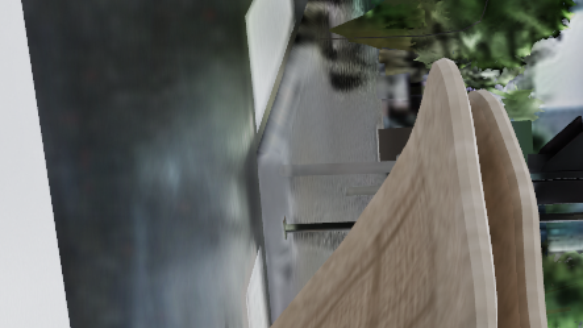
[INFO] pixel <478, 258> vs pixel <37, 268> farther: pixel <37, 268>
[INFO] farther object (pixel <386, 195> | pixel <20, 88>): pixel <20, 88>
[INFO] distance camera to pixel <25, 63>: 471mm
[INFO] pixel <305, 315> distance from viewpoint: 278mm
[INFO] pixel <37, 241> z-depth: 473mm
[INFO] Distance (pixel <386, 195>, pixel <37, 268>): 231mm
[INFO] est. distance pixel <478, 258> to pixel <305, 315>: 76mm
